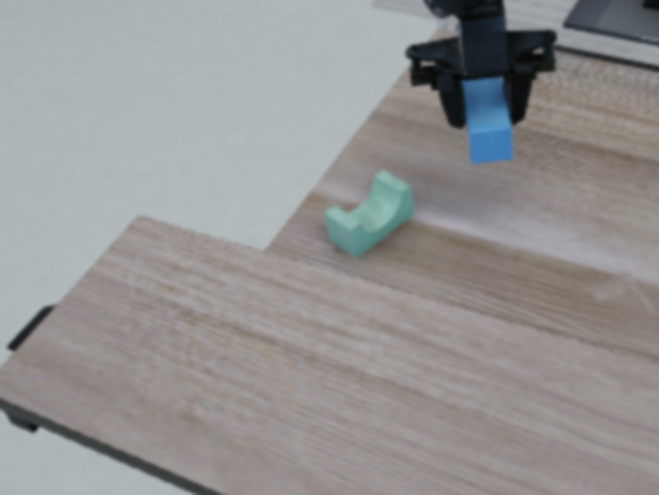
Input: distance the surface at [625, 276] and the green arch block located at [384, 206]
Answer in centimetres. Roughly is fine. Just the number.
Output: 18
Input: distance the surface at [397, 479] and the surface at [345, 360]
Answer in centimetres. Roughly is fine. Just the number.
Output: 8
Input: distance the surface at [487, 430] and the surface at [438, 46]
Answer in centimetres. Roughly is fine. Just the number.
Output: 31
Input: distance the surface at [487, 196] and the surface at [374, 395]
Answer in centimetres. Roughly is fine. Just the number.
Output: 32
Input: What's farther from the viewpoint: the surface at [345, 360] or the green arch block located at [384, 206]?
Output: green arch block located at [384, 206]
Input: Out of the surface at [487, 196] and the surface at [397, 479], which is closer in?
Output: surface at [397, 479]
